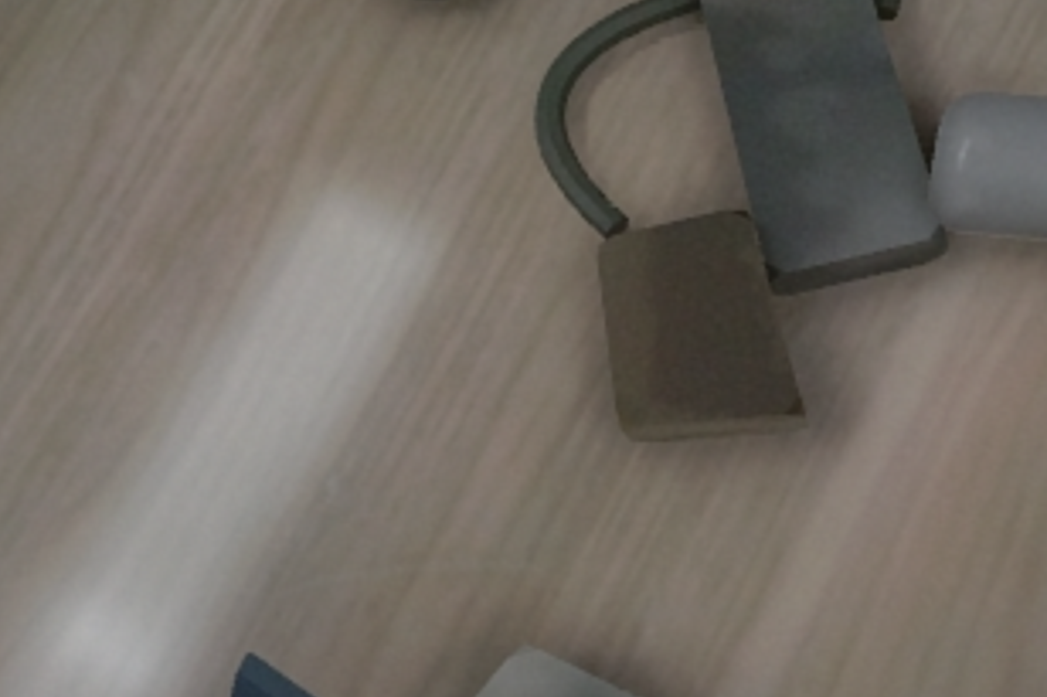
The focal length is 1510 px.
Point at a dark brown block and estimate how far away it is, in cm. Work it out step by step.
Position in the image: (674, 372)
Edges: (673, 221), (716, 438)
Size in pixels = sqrt((716 - 673)^2 + (438 - 221)^2) = 221 px
Actual size ≈ 5.8 cm
Distance from the camera = focal length * actual size / size in pixels = 1510 * 5.8 / 221 = 39.6 cm
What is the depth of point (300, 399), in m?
0.424
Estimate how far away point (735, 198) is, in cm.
42.3
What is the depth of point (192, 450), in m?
0.424
